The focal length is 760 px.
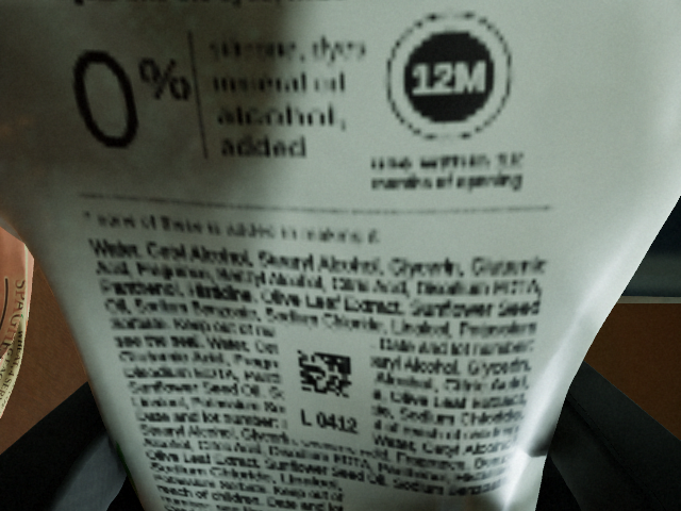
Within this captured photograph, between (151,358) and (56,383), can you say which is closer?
(151,358)

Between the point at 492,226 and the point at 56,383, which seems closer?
the point at 492,226

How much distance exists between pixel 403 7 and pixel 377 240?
0.017m

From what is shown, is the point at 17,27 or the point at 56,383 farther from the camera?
the point at 56,383

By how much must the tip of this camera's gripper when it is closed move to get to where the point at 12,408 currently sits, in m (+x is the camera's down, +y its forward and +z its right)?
(0.095, 0.448, -0.241)

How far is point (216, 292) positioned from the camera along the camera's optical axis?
6.4 cm

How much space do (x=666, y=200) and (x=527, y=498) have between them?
0.040 m

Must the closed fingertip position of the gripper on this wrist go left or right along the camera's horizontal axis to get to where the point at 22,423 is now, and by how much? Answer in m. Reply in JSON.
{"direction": "left", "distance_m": 0.241}

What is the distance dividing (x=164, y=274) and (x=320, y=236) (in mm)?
14

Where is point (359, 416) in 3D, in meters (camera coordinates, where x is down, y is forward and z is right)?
(0.015, 0.069, 0.002)

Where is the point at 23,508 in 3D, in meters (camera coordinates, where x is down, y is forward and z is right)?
(0.021, 0.063, -0.026)

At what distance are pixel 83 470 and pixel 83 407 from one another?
12 millimetres

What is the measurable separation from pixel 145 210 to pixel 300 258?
0.013 meters

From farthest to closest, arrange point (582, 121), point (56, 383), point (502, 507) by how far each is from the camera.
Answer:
point (56, 383)
point (502, 507)
point (582, 121)

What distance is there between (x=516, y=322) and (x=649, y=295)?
1181mm

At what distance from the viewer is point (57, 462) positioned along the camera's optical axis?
0.230 ft

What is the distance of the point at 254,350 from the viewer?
0.067 m

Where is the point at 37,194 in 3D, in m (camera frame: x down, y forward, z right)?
(-0.005, 0.061, -0.024)

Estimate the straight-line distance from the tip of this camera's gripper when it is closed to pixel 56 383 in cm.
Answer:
59.5

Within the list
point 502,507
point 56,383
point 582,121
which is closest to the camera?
point 582,121

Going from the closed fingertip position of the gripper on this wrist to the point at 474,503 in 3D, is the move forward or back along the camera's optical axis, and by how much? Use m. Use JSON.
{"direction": "back", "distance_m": 0.032}

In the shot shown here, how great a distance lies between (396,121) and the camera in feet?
0.178

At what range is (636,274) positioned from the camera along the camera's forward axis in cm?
108.0

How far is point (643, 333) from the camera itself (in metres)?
1.059

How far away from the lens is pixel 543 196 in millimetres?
56

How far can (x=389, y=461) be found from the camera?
7.1 centimetres

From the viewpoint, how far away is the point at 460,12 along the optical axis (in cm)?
5.2
